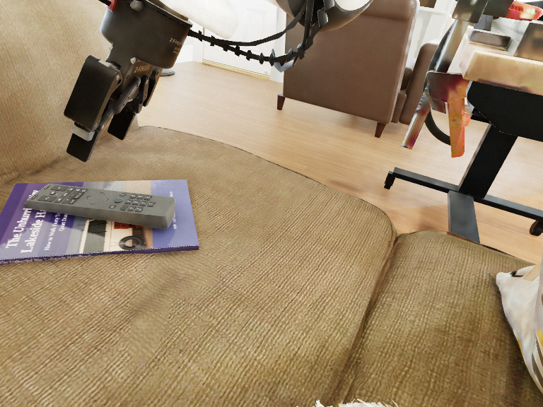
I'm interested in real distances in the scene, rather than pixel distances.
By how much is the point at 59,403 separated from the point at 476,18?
63.8 centimetres

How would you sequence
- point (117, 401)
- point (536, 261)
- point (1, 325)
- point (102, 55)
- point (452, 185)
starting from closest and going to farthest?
point (117, 401)
point (1, 325)
point (102, 55)
point (536, 261)
point (452, 185)

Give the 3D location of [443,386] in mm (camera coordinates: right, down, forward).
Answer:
(164, 176, 354)

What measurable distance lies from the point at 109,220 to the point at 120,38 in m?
0.212

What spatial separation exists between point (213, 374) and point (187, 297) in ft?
0.262

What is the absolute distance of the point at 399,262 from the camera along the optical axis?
515mm

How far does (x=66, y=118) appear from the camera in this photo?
23.10 inches

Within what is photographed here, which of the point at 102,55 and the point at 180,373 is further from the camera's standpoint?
the point at 102,55

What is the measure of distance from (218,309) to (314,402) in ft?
0.398

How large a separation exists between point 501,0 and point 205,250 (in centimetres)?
49.9

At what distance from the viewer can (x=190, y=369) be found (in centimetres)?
31.4

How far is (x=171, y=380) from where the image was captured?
30.5cm

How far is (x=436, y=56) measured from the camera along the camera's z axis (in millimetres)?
948

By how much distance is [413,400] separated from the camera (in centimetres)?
34.1

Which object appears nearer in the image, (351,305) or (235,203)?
(351,305)

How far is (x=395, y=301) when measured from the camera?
0.445 metres

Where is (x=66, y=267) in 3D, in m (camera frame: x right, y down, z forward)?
(-0.218, 0.068, 0.369)

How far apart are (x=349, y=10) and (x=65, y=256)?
36.9 centimetres

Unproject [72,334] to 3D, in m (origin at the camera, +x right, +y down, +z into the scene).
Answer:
(-0.180, 0.119, 0.315)

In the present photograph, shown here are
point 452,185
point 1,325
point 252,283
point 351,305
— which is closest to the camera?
point 1,325

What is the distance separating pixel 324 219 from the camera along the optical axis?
528 millimetres

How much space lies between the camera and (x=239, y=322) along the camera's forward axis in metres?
0.349

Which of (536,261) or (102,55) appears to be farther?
(536,261)
